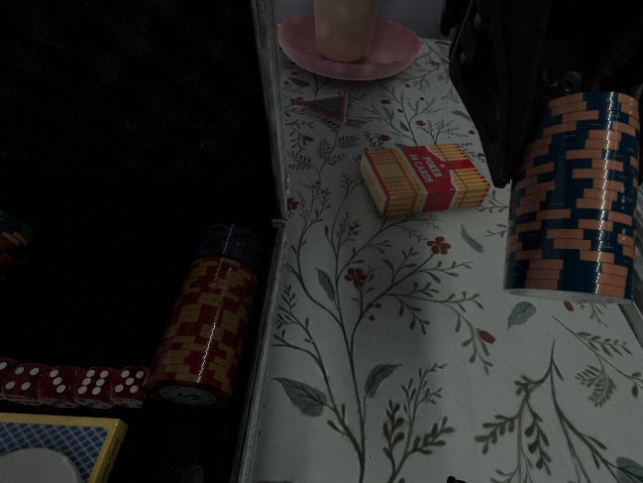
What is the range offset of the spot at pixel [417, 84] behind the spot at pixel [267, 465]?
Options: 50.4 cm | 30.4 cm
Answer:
30.4 cm
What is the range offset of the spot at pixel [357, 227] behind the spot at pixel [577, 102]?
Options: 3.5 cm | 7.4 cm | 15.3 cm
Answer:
15.3 cm
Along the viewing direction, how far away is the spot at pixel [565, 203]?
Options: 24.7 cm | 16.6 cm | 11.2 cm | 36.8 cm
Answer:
11.2 cm
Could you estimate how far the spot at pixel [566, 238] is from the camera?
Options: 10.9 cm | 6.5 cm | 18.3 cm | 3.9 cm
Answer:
10.9 cm
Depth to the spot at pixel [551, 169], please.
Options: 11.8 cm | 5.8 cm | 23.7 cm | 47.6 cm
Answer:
11.8 cm
